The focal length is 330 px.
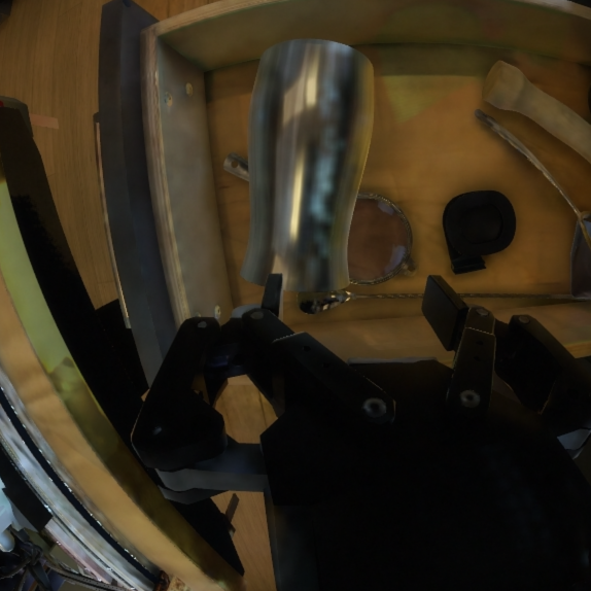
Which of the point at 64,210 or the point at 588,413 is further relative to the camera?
the point at 64,210

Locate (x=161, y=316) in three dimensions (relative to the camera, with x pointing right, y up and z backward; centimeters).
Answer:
(-8.7, -1.3, -20.5)

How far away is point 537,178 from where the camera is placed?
0.742 feet

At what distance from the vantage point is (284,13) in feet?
0.549

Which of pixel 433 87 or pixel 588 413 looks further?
pixel 433 87

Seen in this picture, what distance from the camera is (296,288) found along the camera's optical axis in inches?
8.02

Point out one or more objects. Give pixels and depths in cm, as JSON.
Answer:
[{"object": "black round lid", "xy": [473, 233], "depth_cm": 24.1}, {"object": "wooden muddler", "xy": [523, 94], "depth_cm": 18.0}, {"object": "bar spoon", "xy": [309, 299], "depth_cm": 28.4}, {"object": "cocktail shaker", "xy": [322, 161], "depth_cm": 18.2}]

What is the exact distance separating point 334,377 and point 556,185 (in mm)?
261

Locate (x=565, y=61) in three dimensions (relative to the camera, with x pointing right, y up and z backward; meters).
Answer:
(0.251, 0.224, -0.184)

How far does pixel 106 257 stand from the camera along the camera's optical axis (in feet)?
3.296

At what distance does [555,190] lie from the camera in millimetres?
225

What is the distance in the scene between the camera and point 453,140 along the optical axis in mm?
233

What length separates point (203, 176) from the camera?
0.252 metres

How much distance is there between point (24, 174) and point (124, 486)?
0.940ft

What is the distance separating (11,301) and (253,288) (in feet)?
0.675

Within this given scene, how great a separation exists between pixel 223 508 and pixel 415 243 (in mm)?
1495

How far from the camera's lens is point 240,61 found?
23.7 centimetres
